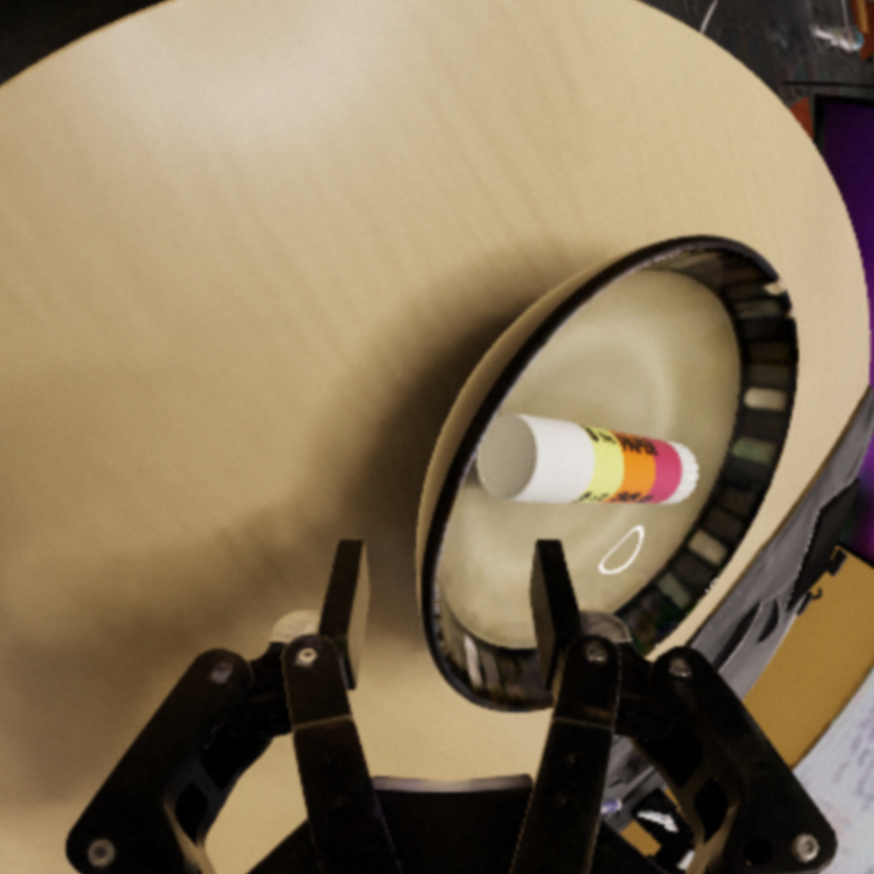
### tool tip to the spot at (627, 67), in tool frame
Use mm. Use signs: + is left and up and forward.
[-71, +148, +105]

### What advance is still needed to bring the fingertips level with the glue stick at pixel (668, 474) in mm?
65

### In the wrist cam view, is the spot at (139, 501) up or down from where the gripper points, and by how much in mm? Count up as positive.
+15

### Sideways, where's the spot at (139, 501) compared to the fingertips in mm? Positive means left.
+95

### How far forward, along the gripper's axis, is the spot at (205, 599) from the tips of the jaws in mm?
10

### What distance along the pointing axis separates the jaws from the spot at (139, 501) in mm?
5

